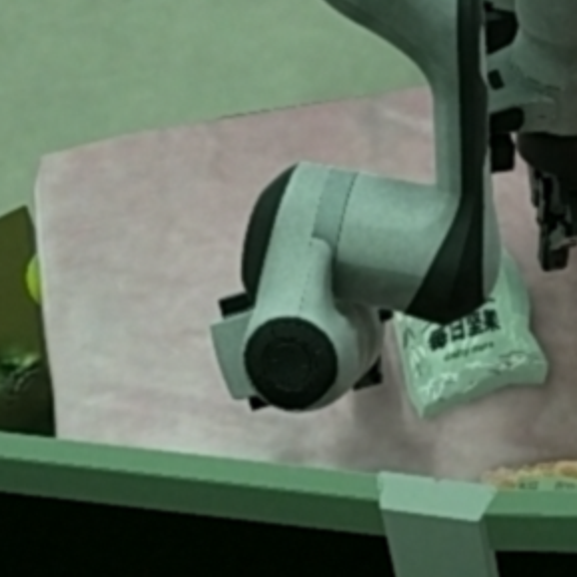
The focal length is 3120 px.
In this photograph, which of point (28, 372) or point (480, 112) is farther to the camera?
point (28, 372)

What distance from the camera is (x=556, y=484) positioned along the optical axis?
2.452 m

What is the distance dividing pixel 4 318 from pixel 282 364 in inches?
43.80

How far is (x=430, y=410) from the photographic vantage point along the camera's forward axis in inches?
99.98

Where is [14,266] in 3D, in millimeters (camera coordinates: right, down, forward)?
(-292, -23, 3354)

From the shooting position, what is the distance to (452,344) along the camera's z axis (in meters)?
2.547

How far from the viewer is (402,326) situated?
257.8 centimetres

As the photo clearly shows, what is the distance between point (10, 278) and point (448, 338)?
905 millimetres

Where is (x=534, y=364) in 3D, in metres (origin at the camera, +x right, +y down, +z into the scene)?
(0.200, 0.062, 2.539)

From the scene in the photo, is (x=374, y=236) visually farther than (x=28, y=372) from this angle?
No

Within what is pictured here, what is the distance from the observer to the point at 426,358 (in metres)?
2.552

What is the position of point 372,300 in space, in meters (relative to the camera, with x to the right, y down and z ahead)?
(0.061, 0.009, 2.279)

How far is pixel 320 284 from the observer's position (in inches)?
88.57

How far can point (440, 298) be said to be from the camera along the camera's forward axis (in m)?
2.253

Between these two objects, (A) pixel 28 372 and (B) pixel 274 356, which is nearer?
(B) pixel 274 356

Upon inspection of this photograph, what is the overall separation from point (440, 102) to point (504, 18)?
22.51 inches

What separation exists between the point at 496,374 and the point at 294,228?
34.4 cm

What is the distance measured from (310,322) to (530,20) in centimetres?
31.5

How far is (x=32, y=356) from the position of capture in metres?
3.284

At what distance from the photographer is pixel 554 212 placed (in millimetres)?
2512

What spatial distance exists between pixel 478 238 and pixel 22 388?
1.147 m
